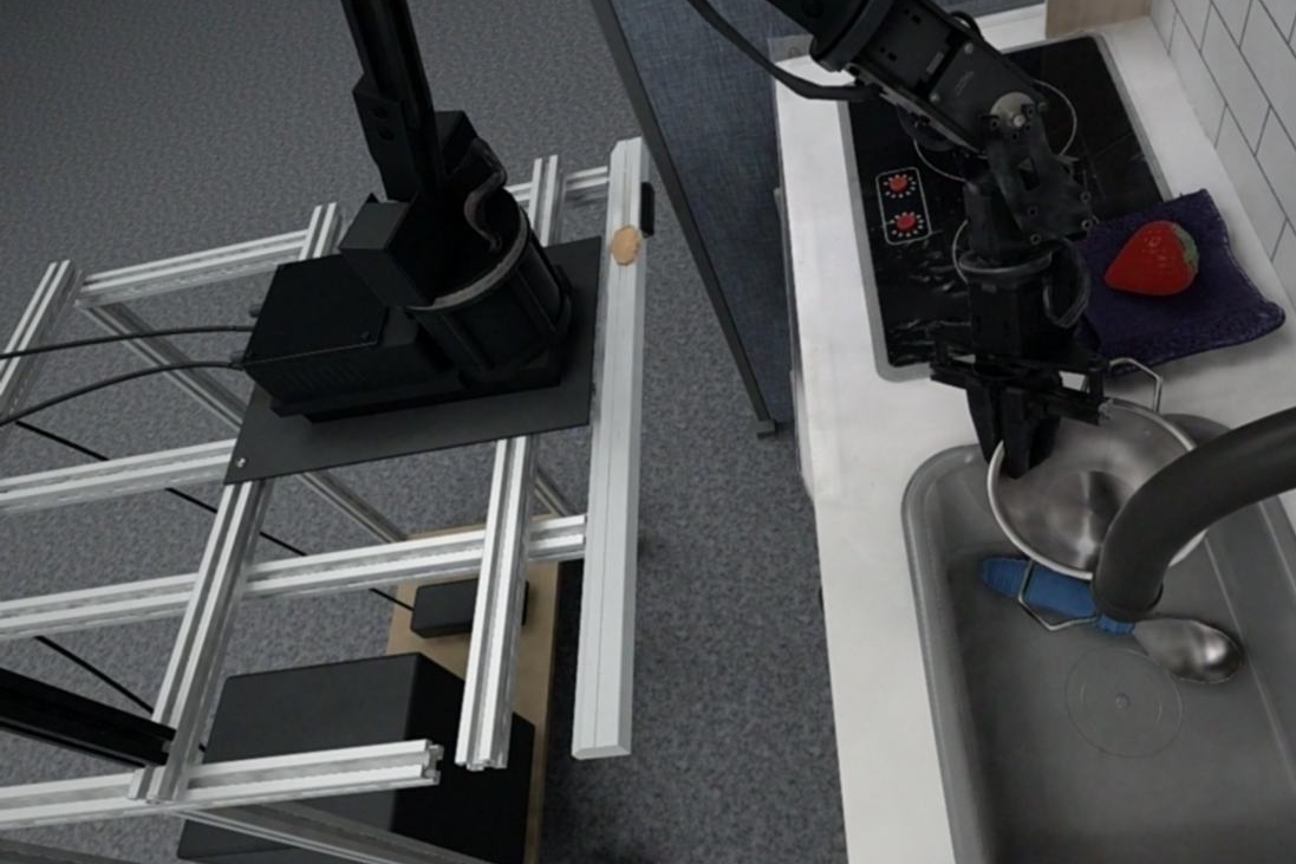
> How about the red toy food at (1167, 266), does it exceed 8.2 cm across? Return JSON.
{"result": false}
